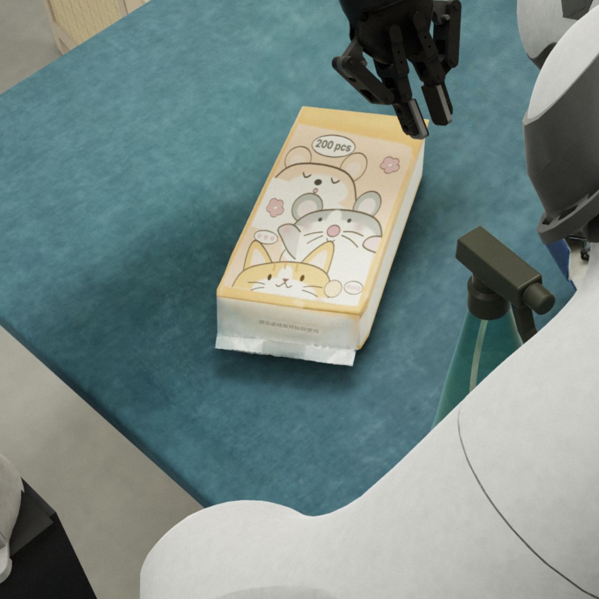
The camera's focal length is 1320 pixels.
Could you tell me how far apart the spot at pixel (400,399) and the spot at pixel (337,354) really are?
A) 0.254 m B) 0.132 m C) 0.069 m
C
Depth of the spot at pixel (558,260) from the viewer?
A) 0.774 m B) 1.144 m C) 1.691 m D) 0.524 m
B
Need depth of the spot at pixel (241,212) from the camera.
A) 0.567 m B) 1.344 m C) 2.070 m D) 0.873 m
B
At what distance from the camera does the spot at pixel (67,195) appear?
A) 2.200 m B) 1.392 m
B
